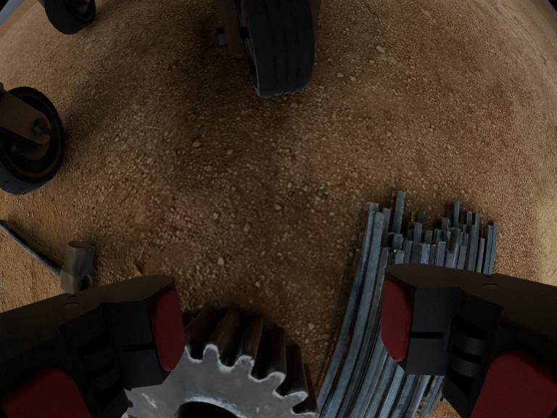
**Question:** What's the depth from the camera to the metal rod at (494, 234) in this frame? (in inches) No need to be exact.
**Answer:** Close to 8 inches.

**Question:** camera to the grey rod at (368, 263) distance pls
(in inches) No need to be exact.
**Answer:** That's 8 inches.

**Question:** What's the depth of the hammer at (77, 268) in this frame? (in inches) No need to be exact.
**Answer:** About 7 inches from the camera.

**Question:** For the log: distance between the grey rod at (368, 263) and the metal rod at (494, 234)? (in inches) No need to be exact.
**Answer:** Around 8 inches.

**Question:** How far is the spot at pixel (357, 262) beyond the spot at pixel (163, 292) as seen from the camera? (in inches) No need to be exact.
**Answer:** The gap is 5 inches.

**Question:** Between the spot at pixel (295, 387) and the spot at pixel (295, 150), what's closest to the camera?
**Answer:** That would be the spot at pixel (295, 387).

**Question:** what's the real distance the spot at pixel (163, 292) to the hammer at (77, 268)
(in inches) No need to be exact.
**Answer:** About 8 inches, straight-line.

